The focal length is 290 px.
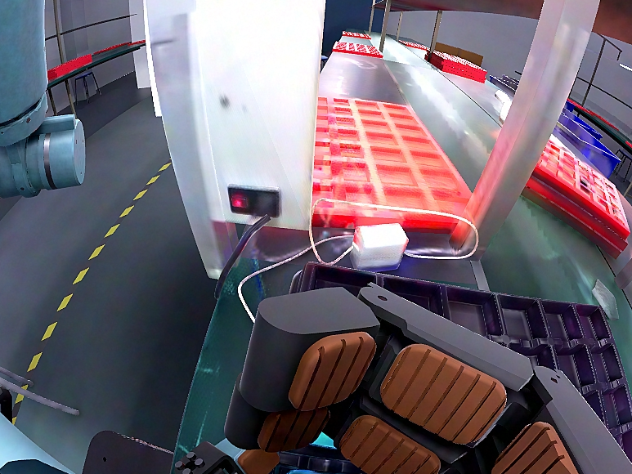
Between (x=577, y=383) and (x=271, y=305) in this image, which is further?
(x=577, y=383)

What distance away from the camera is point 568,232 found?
45.0cm

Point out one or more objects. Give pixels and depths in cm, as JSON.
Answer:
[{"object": "black power switch", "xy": [244, 194], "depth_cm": 26.0}, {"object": "grey scrap", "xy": [600, 295], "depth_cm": 31.7}, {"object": "tray", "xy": [611, 247], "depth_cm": 39.9}, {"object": "white charger", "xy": [382, 244], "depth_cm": 31.2}, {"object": "stool", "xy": [37, 396], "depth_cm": 53.9}]

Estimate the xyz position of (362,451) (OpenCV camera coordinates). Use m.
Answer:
(0.011, 0.054, 0.059)

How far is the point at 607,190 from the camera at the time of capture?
1.619ft

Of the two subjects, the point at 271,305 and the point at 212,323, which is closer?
the point at 271,305

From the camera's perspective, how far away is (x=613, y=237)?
15.55 inches

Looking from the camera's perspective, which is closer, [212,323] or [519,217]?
[212,323]

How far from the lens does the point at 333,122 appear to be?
2.045ft

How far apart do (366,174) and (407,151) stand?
0.440ft

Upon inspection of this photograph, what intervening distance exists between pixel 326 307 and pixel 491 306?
289 mm

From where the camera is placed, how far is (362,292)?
6.6 centimetres

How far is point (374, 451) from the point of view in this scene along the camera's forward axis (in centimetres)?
5.9

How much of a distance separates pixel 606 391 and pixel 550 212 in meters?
0.417

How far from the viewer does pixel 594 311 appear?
0.875 feet

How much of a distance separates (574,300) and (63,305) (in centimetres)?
178.6

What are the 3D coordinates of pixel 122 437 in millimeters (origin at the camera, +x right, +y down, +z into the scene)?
(-493, 494, 499)

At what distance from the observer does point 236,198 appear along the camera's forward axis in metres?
0.256
